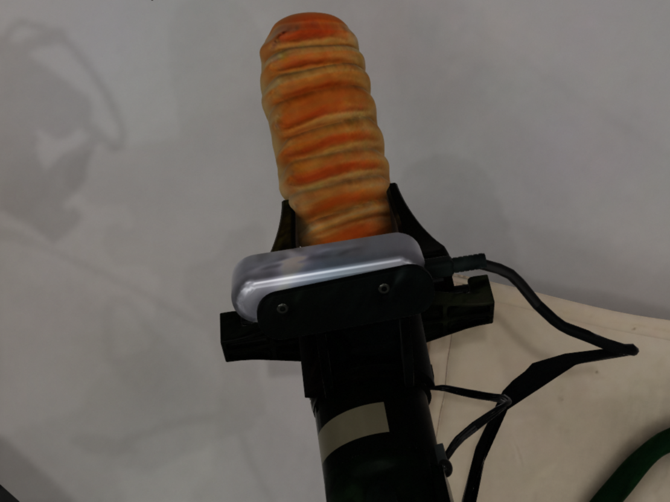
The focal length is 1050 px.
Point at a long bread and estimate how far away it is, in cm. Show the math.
Location: (343, 162)
Endpoints: (271, 138), (376, 116)
Apparent span = √((376 − 271)² + (138 − 116)²) = 107 px
True span ≈ 6.3 cm
Depth = focal length × true span ÷ apparent span = 1050 × 6.3 ÷ 107 = 61.8 cm
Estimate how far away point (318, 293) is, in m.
0.468
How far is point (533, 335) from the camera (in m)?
0.702
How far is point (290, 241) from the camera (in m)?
0.575
